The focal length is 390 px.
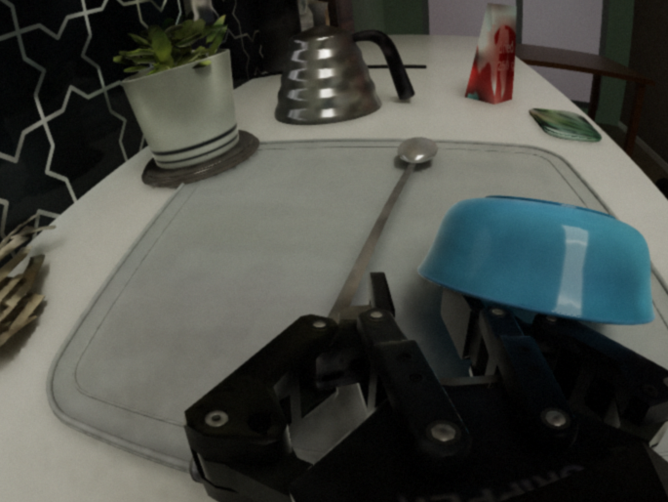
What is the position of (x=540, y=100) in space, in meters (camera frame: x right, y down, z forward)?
(0.335, -0.247, 0.538)

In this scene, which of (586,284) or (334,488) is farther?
(586,284)

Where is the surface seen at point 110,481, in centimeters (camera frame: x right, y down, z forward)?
(-10.4, 10.6, 13.7)

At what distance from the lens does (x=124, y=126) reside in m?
0.461

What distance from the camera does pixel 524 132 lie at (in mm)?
419

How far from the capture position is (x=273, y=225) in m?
0.291

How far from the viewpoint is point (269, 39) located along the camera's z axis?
31.01 inches

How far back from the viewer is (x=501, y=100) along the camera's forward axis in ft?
1.709

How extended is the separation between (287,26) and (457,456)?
0.902 m

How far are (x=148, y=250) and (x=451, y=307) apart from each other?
9.14 inches

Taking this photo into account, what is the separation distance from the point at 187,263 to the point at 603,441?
25.9 cm

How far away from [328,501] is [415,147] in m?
0.317

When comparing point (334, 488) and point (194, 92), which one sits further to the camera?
point (194, 92)

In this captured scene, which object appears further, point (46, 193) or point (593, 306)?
point (46, 193)

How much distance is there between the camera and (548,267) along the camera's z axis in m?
0.117

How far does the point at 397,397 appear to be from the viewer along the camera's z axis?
79 millimetres

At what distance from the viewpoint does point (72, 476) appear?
0.137m
